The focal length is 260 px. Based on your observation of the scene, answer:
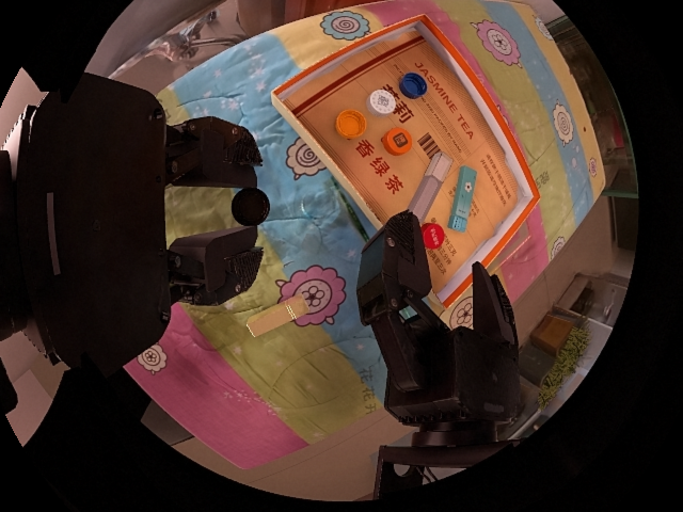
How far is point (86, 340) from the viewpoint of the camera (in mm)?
38

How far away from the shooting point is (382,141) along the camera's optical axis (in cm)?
25.9

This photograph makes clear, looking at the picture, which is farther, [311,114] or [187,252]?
[311,114]

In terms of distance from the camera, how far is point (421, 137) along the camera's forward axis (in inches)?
10.51

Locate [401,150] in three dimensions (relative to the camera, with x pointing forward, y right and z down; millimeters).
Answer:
(252, 64, -112)

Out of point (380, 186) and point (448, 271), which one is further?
point (448, 271)

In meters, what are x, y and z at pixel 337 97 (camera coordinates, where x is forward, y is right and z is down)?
(0.240, -0.004, -0.170)

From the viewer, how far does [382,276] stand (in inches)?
5.21

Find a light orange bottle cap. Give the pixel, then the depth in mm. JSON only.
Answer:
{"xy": [353, 128], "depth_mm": 248}

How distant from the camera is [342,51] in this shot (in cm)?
20.6

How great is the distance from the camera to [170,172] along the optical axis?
83mm

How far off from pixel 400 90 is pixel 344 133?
0.096m

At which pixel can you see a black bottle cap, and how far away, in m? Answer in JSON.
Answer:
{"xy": [251, 210], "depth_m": 0.196}

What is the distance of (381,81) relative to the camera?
0.804 feet

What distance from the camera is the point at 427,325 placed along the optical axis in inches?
5.34

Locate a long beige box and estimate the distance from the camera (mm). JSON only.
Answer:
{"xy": [299, 305], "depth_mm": 258}

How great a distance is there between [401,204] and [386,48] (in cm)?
19.9

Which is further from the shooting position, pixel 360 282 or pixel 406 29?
pixel 406 29

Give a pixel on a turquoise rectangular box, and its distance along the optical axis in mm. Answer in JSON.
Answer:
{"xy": [469, 187], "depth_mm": 280}

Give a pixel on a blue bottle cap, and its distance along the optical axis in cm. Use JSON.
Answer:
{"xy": [412, 86], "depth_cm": 25.1}

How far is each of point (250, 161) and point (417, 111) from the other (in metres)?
0.213

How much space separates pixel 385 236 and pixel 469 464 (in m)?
0.134
